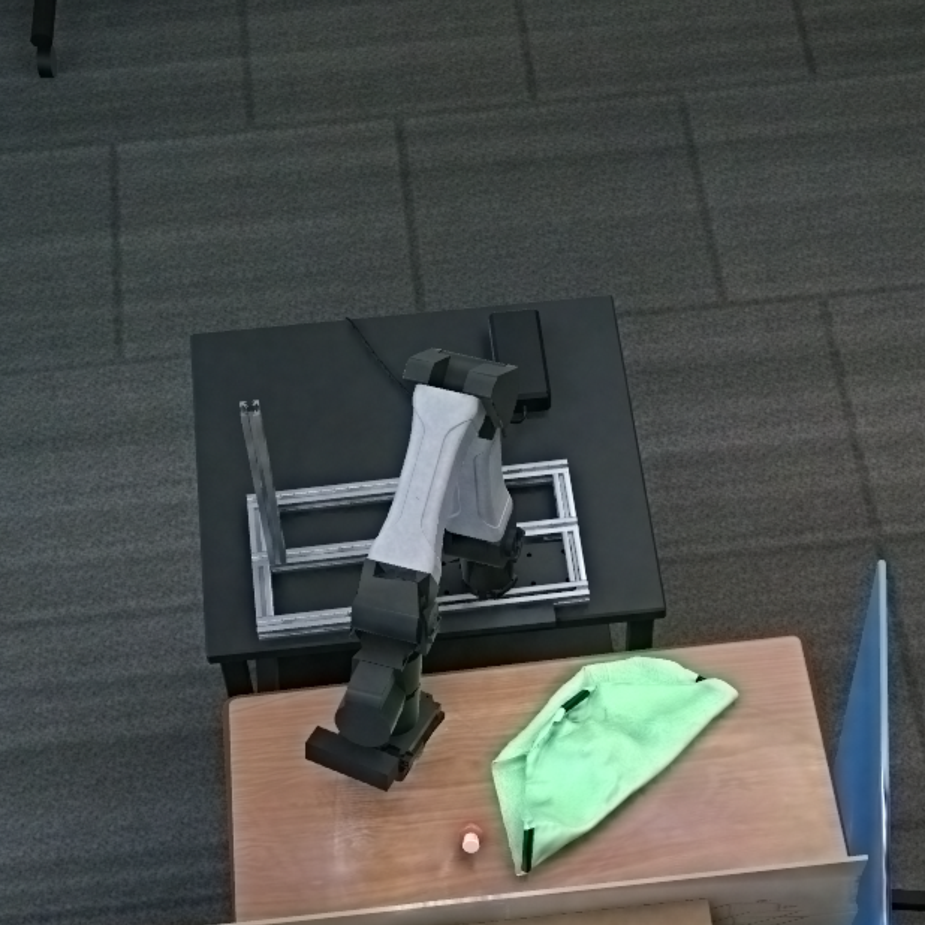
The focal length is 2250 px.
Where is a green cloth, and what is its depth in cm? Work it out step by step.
Pixel: (668, 707)
Edge pixels: (505, 826), (681, 666)
Size in pixels = √((681 − 505)² + (826 − 666)²) = 238 px
True size ≈ 27.1 cm
Distance = focal length × true size ÷ size in pixels = 2250 × 27.1 ÷ 238 = 256.2 cm
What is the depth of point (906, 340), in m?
3.685
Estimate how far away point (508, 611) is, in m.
2.565
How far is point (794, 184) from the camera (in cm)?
385.9
